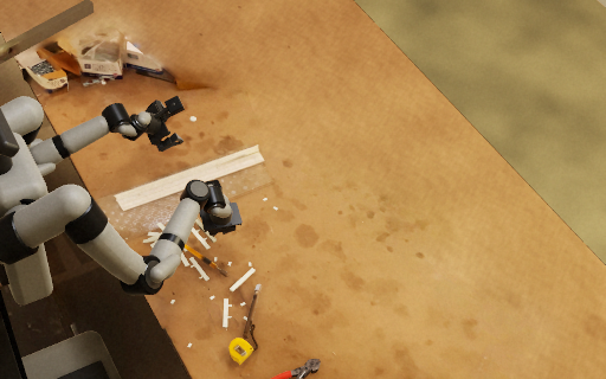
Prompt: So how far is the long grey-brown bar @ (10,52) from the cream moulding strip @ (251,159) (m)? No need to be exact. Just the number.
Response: 0.9

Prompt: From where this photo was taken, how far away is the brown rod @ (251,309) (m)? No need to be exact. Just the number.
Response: 2.2

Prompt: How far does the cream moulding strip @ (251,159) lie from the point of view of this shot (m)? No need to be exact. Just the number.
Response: 2.6

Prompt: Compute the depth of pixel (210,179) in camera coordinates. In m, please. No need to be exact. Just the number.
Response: 2.5

